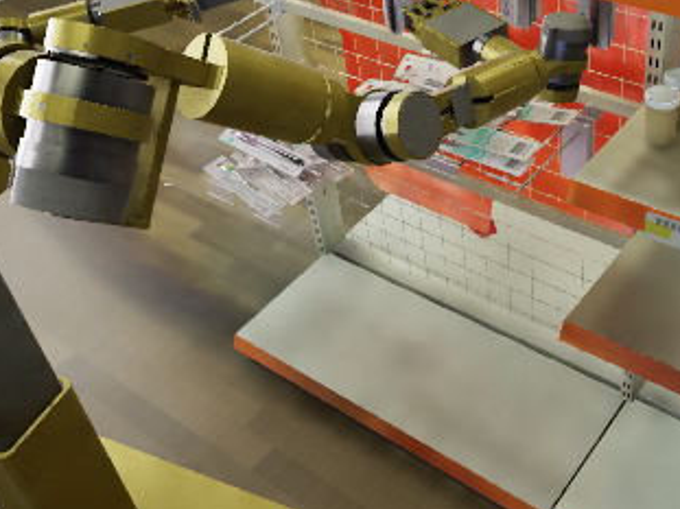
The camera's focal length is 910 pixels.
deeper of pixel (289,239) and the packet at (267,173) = Pixel (289,239).
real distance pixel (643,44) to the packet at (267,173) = 0.8 meters.
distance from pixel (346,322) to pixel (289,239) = 0.5 meters.
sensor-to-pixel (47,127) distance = 0.7 meters.
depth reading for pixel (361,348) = 2.2 meters.
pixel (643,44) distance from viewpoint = 1.5 meters.
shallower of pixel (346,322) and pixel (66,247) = Pixel (346,322).
